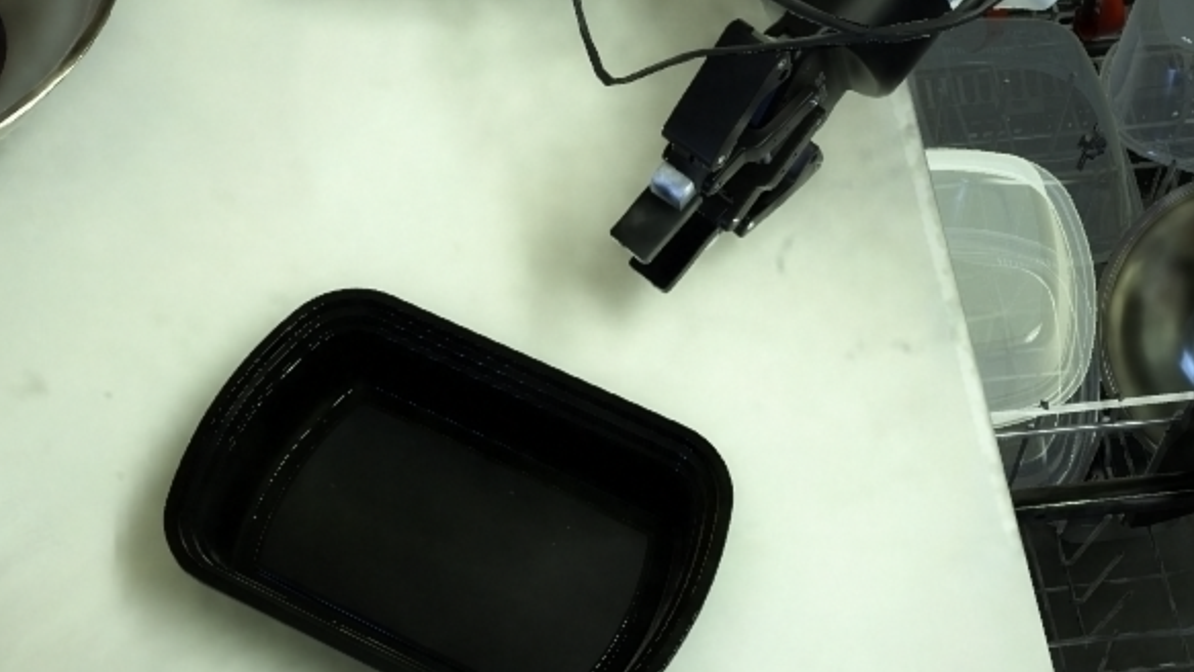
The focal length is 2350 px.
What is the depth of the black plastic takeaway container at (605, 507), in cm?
100.0
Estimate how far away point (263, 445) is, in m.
1.018
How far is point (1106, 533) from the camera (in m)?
1.831
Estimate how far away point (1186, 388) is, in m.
1.384
